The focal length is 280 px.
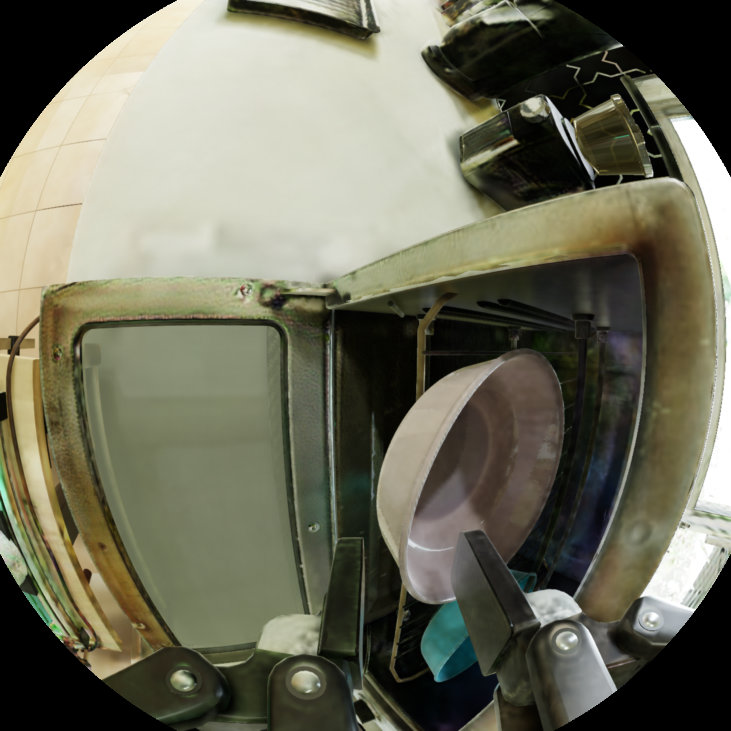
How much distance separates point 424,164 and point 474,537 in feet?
1.310

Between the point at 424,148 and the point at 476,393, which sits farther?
the point at 424,148

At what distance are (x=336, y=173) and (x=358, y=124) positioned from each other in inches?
3.56

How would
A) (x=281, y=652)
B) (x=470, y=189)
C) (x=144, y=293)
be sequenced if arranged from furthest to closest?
(x=470, y=189), (x=144, y=293), (x=281, y=652)

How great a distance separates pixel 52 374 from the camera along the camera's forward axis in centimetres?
9.2

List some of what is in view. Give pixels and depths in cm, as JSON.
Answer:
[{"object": "pink bowl", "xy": [482, 453], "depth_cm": 14.5}, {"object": "coffee grinder", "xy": [526, 166], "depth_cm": 27.2}]

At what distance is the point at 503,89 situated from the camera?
30.9 centimetres

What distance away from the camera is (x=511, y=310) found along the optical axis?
0.144 metres

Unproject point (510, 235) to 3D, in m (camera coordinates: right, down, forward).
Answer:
(0.041, -0.036, 0.066)

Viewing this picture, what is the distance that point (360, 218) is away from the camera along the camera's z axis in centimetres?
26.5

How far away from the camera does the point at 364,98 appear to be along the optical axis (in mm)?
252

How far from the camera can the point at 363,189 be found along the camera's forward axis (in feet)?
0.866

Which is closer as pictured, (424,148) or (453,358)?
(453,358)

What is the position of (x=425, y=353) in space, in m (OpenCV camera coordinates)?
(0.026, -0.005, 0.123)

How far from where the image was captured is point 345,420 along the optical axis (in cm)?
18.9

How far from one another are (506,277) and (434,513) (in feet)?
0.380

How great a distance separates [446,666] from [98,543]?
28.3cm

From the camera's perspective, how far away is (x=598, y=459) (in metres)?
0.240
